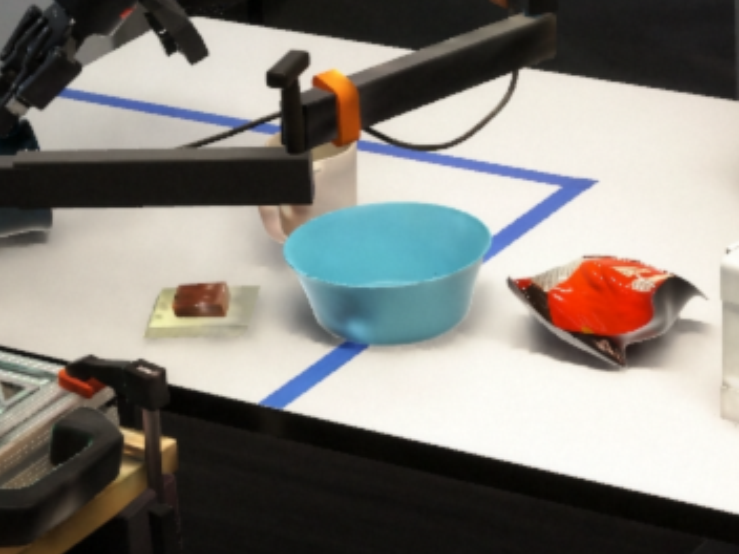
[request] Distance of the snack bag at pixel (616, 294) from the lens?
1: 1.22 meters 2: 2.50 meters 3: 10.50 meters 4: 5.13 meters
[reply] 2
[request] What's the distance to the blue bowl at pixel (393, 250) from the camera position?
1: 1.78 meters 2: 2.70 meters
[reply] 2
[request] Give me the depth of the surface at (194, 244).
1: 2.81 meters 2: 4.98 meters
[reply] 1
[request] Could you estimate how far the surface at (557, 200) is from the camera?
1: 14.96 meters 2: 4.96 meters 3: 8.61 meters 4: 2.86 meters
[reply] 4
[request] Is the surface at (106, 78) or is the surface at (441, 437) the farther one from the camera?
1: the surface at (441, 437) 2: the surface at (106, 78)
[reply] 2
